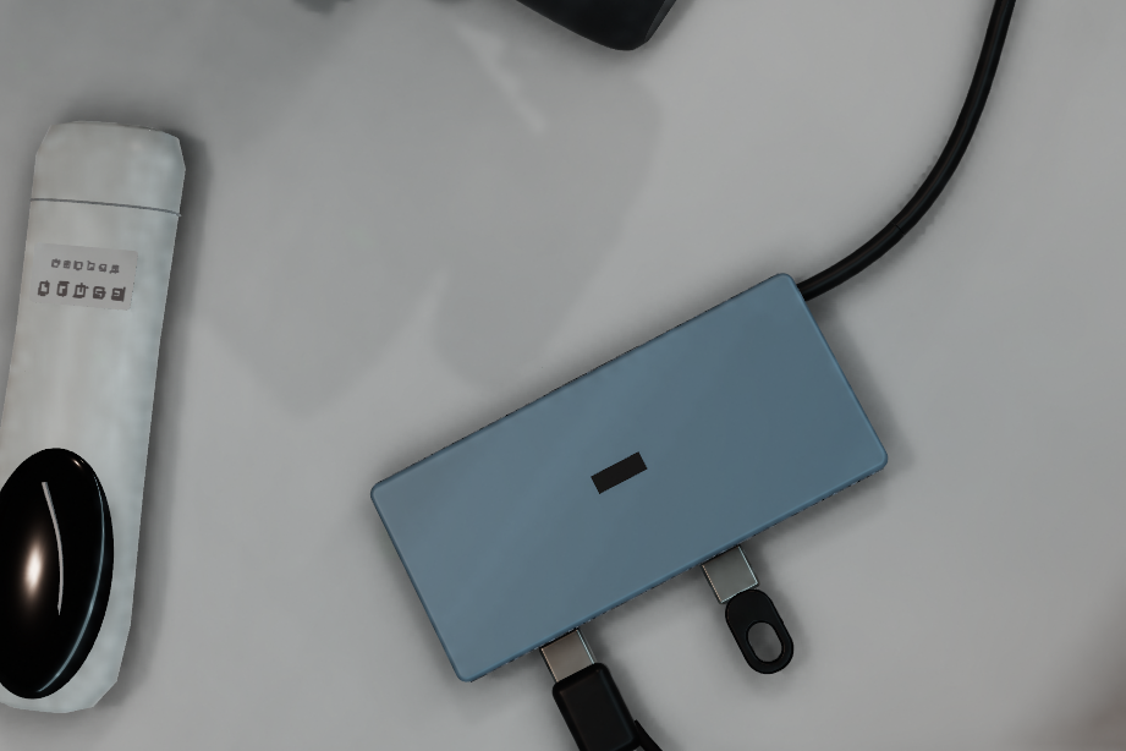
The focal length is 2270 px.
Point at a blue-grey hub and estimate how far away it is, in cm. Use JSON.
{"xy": [514, 546], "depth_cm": 58.4}
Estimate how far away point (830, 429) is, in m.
0.578
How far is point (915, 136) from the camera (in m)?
0.606
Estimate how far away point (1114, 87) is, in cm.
60.1
